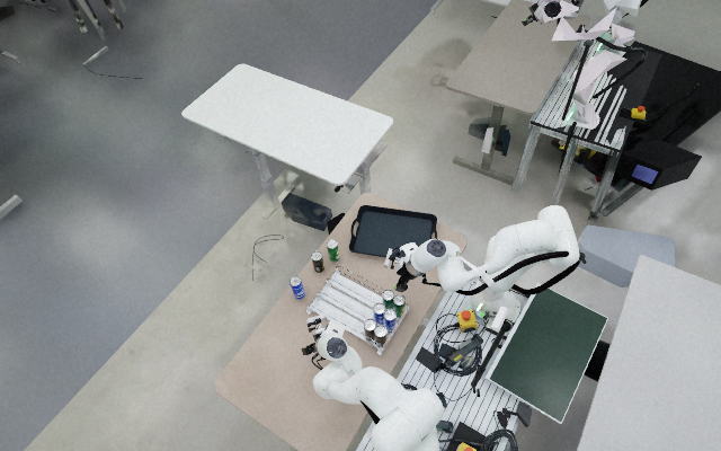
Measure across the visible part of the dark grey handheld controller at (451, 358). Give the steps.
Physical size ≈ 25.8 cm
Edges: (434, 372), (479, 337)
Size in the image = √((479 − 434)² + (372 − 337)²) = 57 px
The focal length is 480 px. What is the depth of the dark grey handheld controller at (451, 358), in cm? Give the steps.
Depth = focal length × physical size / size in the image = 480 × 25.8 / 57 = 217.3 cm
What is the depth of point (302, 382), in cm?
196.0
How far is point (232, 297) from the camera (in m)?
3.247
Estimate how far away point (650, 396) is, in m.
1.904
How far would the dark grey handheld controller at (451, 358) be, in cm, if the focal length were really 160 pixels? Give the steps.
Depth = focal length × physical size / size in the image = 160 × 25.8 / 57 = 72.4 cm
